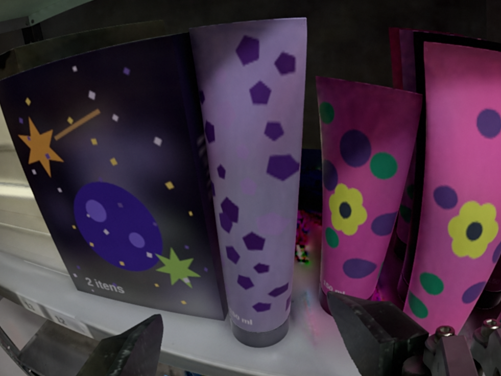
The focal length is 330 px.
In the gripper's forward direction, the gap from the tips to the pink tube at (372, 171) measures 0.056m.
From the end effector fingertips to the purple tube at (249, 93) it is 0.102m.
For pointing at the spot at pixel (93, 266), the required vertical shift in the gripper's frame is down.
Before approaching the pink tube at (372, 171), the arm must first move 0.081m to the right and 0.061m up.
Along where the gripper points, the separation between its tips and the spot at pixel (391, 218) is 0.061m.
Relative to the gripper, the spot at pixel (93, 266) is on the left.
